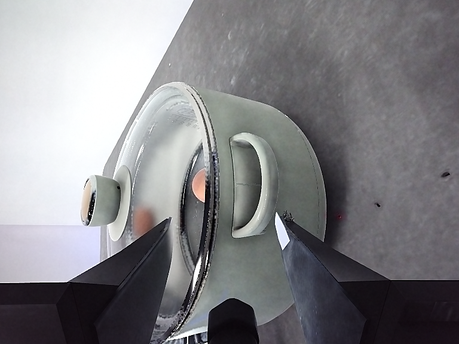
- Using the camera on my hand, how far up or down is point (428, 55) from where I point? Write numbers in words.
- seventy-seven millimetres up
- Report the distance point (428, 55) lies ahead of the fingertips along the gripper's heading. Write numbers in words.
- one hundred twelve millimetres
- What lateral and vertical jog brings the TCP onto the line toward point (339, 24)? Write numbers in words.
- one hundred seventeen millimetres right, then one hundred six millimetres up
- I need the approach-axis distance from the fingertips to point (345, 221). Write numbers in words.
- one hundred two millimetres
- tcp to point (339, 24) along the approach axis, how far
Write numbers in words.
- one hundred ninety-nine millimetres
